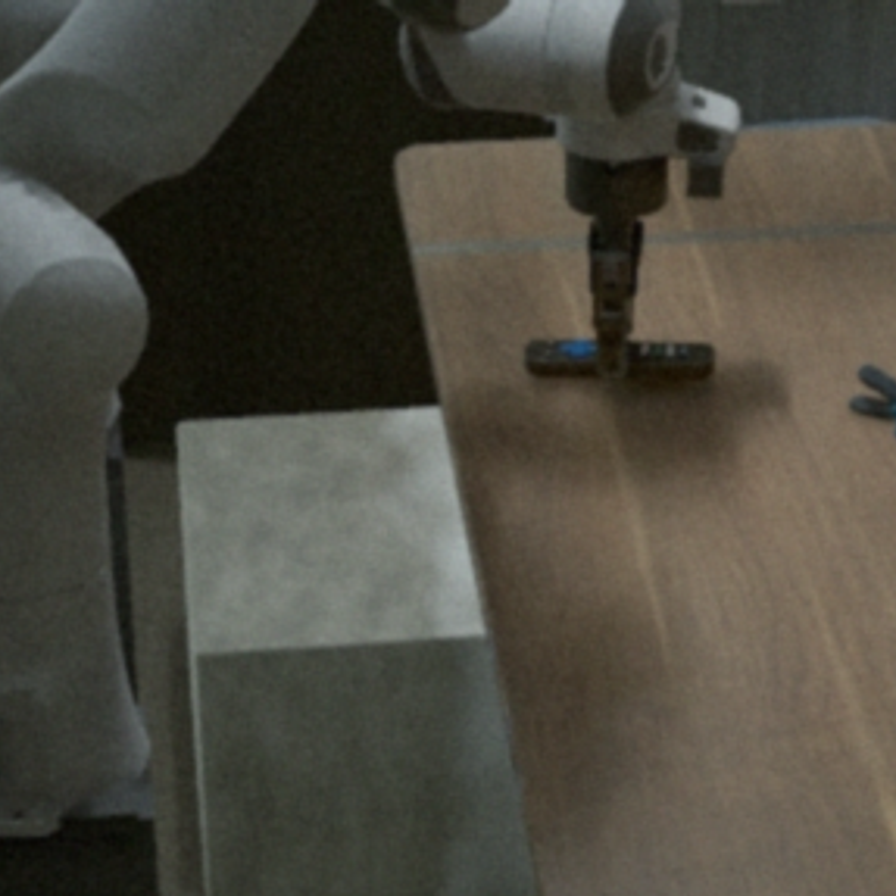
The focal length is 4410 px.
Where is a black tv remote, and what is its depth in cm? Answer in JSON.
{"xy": [666, 366], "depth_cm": 322.3}
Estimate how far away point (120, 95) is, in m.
2.533
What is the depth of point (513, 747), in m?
2.772
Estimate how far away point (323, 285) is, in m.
5.000
